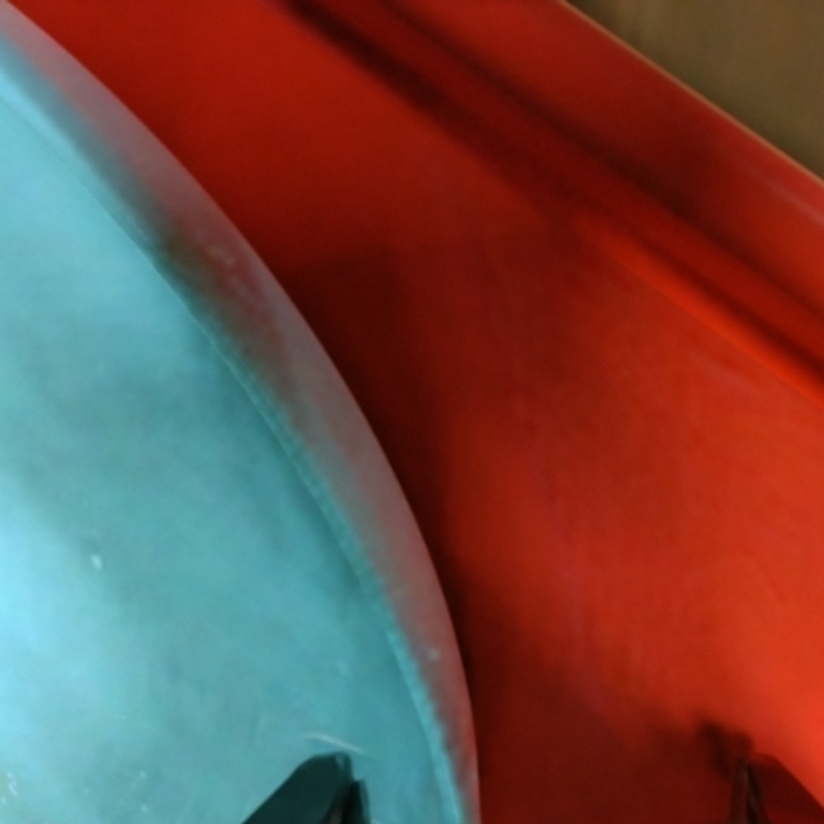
> How much left-right adjustment before the fingers are lined up with the spot at x=304, y=668? Tell me briefly.
For the spot at x=304, y=668: 27 millimetres left.
> Lateral offset, tool tip to the spot at x=682, y=647? Tell me briefly.
Close to 13 millimetres right.
> Going 10 millimetres along the direction the fingers point: short of the spot at x=304, y=668 still?
Yep.
> How deep is the spot at x=682, y=647 relative to the fingertips, in the gripper's pointing direction? Tell me briefly.
Something like 9 millimetres.
